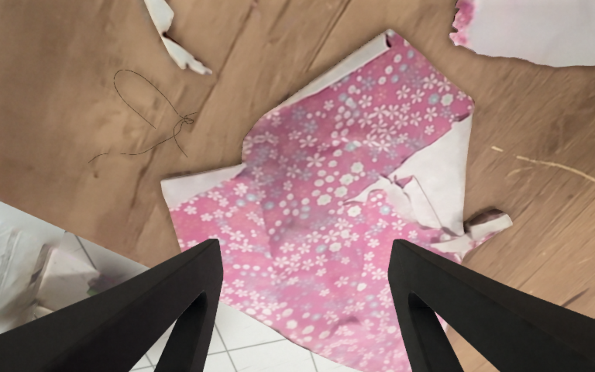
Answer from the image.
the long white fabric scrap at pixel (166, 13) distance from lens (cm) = 17.8
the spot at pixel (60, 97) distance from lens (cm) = 19.7
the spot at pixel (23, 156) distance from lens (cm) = 21.1
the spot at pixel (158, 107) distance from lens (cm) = 20.0
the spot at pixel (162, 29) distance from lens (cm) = 18.0
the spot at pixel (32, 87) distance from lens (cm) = 19.5
